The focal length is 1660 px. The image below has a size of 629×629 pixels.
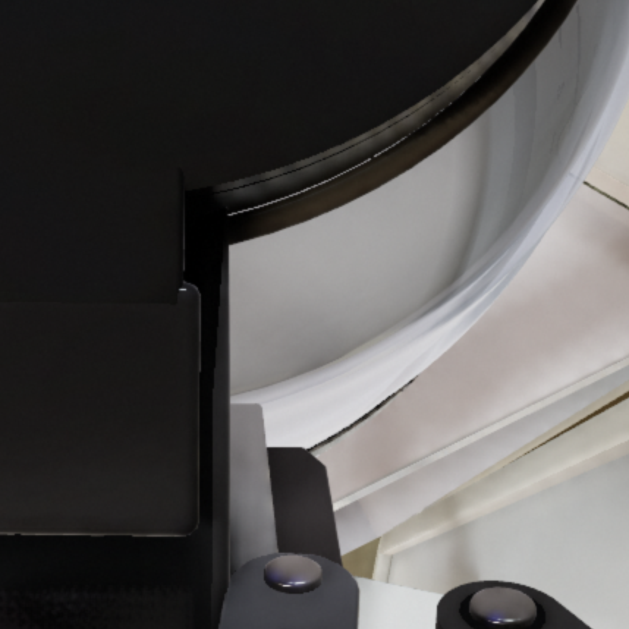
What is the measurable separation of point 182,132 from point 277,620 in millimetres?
46

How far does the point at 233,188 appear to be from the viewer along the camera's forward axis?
0.519 feet

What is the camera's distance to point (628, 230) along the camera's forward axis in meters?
0.379

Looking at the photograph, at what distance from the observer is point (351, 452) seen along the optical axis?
0.363m

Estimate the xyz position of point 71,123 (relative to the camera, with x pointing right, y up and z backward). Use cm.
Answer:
(-2.3, 1.8, -15.3)

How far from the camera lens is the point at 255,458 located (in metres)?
0.180

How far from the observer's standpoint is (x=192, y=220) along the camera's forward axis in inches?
6.47

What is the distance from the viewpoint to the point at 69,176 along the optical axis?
6.01 inches

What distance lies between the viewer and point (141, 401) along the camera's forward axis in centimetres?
14.9

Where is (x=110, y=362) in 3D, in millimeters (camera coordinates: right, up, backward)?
(-18, -4, -149)

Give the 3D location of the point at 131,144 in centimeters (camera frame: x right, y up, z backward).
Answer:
(-1.7, 1.6, -15.4)

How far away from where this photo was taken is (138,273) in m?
0.151

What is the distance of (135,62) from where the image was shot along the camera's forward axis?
6.11 inches
